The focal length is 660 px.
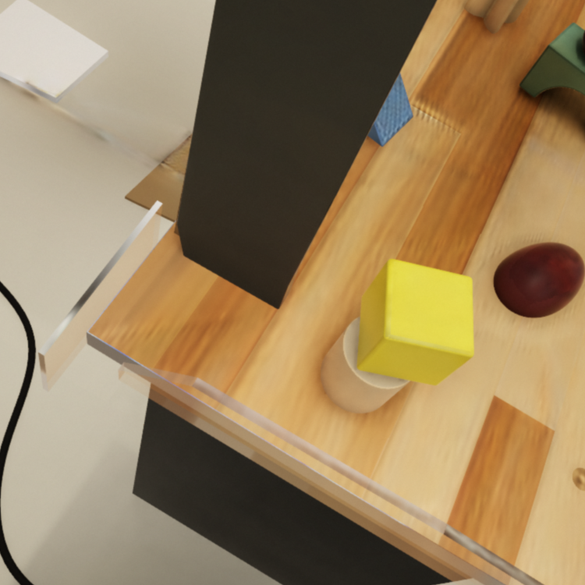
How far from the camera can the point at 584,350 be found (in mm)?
289

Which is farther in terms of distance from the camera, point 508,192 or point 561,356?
point 508,192

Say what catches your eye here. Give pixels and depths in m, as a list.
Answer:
- dark red egg (531,285): 0.283 m
- yellow cube (396,310): 0.205 m

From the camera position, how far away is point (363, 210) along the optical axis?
0.29 m

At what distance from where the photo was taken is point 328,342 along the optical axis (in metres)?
0.26

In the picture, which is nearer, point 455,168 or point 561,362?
point 561,362

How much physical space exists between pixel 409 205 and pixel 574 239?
0.08 m

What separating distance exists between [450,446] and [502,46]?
23.6 cm

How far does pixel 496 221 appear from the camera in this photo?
0.31 meters

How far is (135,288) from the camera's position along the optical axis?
252 millimetres

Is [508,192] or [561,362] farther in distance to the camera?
[508,192]

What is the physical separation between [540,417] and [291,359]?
0.10m

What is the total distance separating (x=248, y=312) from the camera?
258 millimetres

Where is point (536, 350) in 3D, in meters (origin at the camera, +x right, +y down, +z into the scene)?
(0.104, 0.025, 0.283)

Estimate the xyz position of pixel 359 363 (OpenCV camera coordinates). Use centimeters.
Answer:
(2.2, 2.4, 22.1)

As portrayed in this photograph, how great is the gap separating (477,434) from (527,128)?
0.567ft

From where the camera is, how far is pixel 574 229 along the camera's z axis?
32.0 cm

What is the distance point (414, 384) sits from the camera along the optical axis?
261 millimetres
